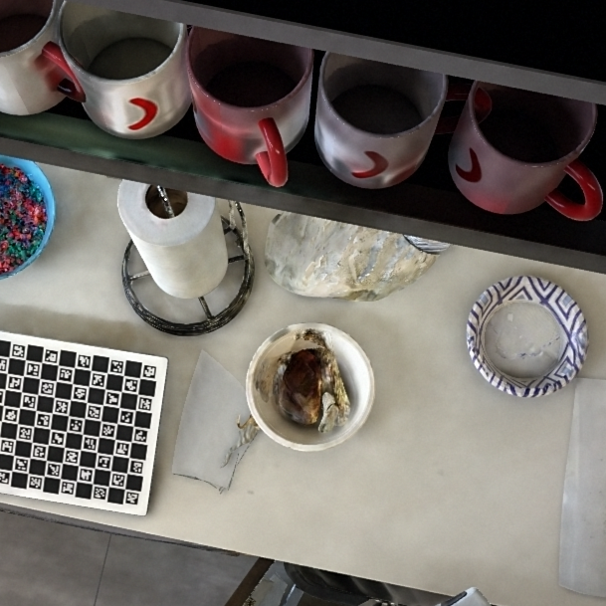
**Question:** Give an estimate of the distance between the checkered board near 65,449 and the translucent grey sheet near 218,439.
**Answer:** The distance is about 0.2 meters.

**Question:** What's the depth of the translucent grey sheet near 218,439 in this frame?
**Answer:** 1.4 meters from the camera.

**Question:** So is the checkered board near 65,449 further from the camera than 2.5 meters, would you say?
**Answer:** Nope.

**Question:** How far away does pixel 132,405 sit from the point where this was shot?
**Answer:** It's roughly 1.4 meters from the lens.

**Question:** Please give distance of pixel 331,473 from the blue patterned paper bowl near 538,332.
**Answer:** Around 0.3 meters, point to point.

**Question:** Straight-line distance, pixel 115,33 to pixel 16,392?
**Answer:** 0.7 meters or so.

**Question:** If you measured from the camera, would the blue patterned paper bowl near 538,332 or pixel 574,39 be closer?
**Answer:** The closer one is pixel 574,39.

